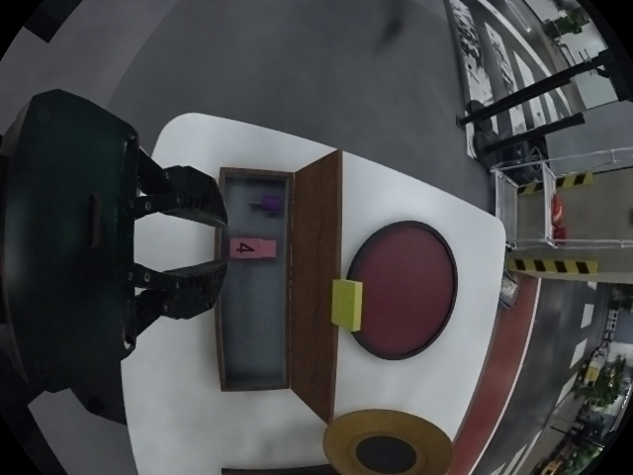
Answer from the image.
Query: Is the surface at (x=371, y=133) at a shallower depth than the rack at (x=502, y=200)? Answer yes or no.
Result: Yes.
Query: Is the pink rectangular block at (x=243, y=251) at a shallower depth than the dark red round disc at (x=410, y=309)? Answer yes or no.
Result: Yes.
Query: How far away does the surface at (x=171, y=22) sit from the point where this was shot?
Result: Somewhere near 873 millimeters.
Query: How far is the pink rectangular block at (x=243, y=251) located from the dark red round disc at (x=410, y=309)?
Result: I get 229 millimeters.
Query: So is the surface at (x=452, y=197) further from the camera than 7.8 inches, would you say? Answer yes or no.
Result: Yes.
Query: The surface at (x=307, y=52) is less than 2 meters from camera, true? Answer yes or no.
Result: Yes.
